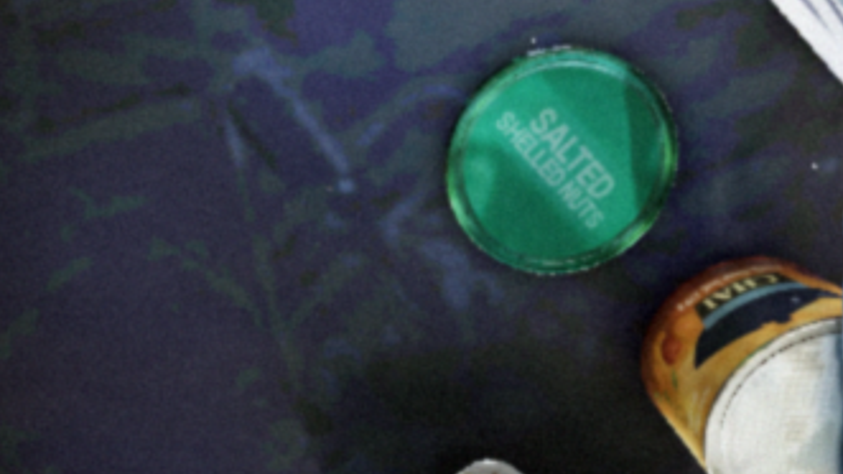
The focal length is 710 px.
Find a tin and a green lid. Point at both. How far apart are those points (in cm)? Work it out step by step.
Tin: at (734, 304), depth ~ 25.9 cm
Green lid: at (564, 179), depth ~ 27.2 cm
Offset in the image plane ~ 7.5 cm
Depth offset = 27.2 - 25.9 = 1.3 cm
Distance = sqrt(offset in the image plane**2 + depth offset**2) = sqrt(7.5**2 + 1.3**2) = 7.6 cm
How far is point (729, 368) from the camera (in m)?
0.240
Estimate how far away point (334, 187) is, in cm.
28.2
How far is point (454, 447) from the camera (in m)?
0.321
